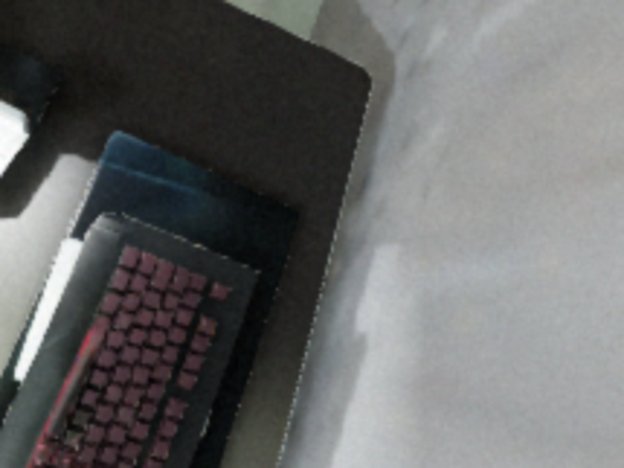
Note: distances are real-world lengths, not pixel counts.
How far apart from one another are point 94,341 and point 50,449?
104mm

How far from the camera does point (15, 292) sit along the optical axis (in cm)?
80.6

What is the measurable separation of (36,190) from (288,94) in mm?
338

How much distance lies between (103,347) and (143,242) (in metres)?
0.11

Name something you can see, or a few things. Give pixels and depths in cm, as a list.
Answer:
- white strip (68, 251): 80.6 cm
- black keyboard (71, 428): 75.2 cm

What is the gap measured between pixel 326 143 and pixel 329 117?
3.8 centimetres

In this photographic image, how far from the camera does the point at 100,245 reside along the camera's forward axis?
0.78 meters

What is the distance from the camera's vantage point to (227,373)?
85.9cm

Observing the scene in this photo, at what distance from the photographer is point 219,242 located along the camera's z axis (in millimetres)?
878

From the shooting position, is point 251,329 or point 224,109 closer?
point 251,329

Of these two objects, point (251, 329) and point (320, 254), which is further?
point (320, 254)

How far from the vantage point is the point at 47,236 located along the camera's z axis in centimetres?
82.6

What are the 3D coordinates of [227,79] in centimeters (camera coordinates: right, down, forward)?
(-10.8, -19.9, 94.2)

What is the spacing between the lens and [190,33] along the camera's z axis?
93.1cm

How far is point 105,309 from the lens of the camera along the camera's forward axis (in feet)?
2.52

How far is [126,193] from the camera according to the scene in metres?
0.84

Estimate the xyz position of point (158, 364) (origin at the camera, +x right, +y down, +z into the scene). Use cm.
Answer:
(-15.7, 13.1, 78.7)
